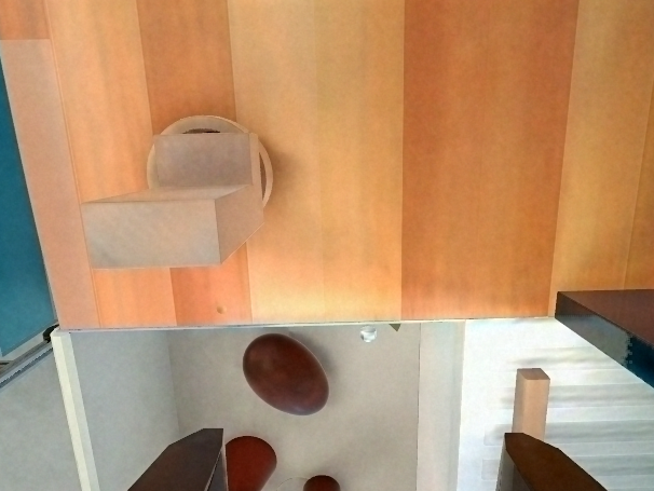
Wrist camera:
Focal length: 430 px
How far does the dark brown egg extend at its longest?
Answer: 5.8 centimetres
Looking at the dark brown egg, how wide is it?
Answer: 3.8 centimetres
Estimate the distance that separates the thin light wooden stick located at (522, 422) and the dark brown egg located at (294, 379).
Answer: 12.0 centimetres
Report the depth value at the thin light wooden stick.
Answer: 17.6 centimetres
